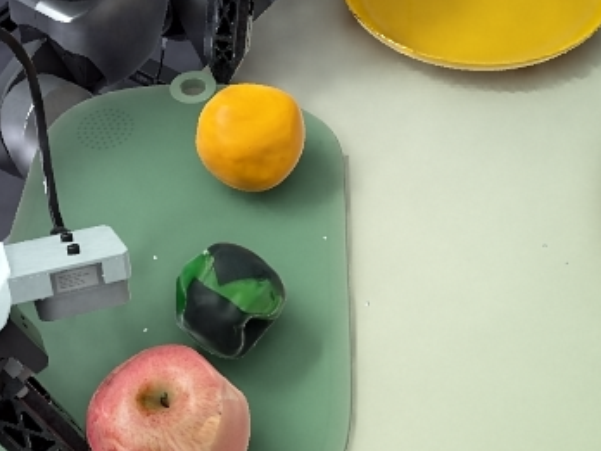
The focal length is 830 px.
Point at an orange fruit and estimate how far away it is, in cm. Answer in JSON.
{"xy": [228, 158], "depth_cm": 48.4}
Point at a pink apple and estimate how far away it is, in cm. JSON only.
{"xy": [196, 417], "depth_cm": 36.2}
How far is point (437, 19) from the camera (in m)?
0.615
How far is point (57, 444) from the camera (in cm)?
38.4
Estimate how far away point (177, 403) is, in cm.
37.0
